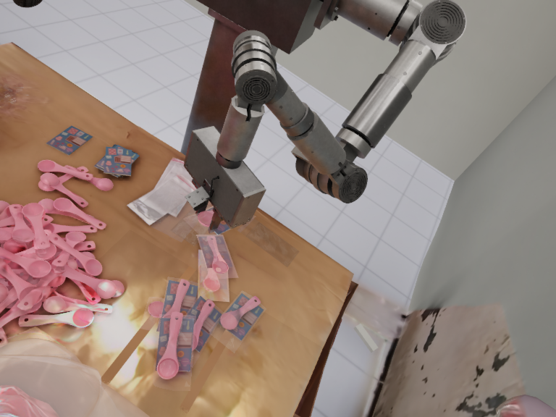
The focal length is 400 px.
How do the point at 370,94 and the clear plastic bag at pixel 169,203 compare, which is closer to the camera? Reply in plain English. Closer: the point at 370,94
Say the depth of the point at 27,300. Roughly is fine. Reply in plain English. The camera is 69 centimeters from the point at 27,300.
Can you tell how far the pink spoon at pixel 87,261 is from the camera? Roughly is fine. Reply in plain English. Approximately 79 centimeters.
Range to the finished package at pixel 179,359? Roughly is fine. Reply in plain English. That's 72 centimeters.
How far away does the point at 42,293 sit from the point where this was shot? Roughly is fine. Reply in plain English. I'd estimate 71 centimeters.
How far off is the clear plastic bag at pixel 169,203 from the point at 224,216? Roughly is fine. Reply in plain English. About 36 centimeters, straight-line.
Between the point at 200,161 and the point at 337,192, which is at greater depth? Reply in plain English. I think the point at 337,192.
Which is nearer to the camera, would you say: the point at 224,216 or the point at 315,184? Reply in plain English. The point at 224,216 is closer to the camera.
